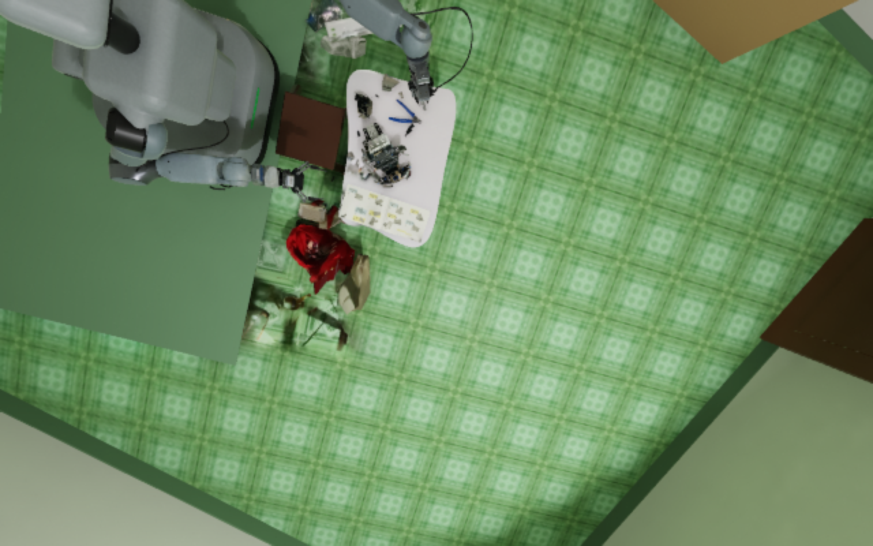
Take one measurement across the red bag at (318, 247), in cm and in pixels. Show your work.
Physical size ≈ 26.8 cm
Edges: (305, 225), (335, 274)
Size in pixels = sqrt((335 - 305)^2 + (274 - 225)^2) = 57 px
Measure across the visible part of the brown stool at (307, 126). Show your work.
Physical size ≈ 26.2 cm
Edges: (279, 122), (342, 133)
Size in pixels = sqrt((342 - 279)^2 + (133 - 122)^2) = 64 px
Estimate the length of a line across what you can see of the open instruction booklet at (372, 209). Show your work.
Physical size ≈ 35.2 cm
Edges: (344, 200), (425, 226)
Size in pixels = sqrt((425 - 344)^2 + (226 - 200)^2) = 85 px
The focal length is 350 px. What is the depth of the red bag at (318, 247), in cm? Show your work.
Depth = focal length * physical size / size in pixels = 350 * 26.8 / 57 = 164.6 cm
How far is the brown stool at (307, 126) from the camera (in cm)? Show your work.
Depth = focal length * physical size / size in pixels = 350 * 26.2 / 64 = 143.3 cm
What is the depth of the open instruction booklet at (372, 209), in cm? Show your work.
Depth = focal length * physical size / size in pixels = 350 * 35.2 / 85 = 144.9 cm
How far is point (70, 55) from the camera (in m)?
1.138
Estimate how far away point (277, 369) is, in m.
1.847
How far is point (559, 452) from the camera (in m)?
2.026
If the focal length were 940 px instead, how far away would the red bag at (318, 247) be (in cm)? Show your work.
Depth = focal length * physical size / size in pixels = 940 * 26.8 / 57 = 442.0 cm
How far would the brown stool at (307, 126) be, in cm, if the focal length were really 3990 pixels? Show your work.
Depth = focal length * physical size / size in pixels = 3990 * 26.2 / 64 = 1633.4 cm
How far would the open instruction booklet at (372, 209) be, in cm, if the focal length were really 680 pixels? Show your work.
Depth = focal length * physical size / size in pixels = 680 * 35.2 / 85 = 281.6 cm
